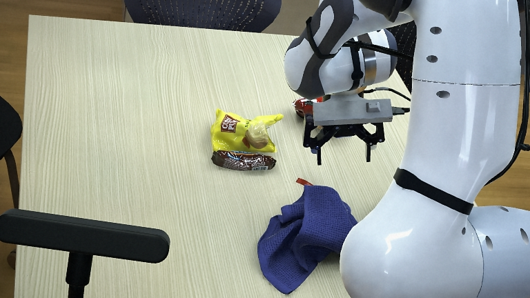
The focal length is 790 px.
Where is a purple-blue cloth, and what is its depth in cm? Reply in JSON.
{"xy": [303, 221], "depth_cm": 134.0}
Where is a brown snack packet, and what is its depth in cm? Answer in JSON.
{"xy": [234, 156], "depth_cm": 156.6}
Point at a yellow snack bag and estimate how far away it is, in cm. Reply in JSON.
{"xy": [229, 132], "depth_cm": 157.7}
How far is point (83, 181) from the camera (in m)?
1.449
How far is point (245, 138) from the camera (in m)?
1.584
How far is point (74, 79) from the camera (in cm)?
170.2
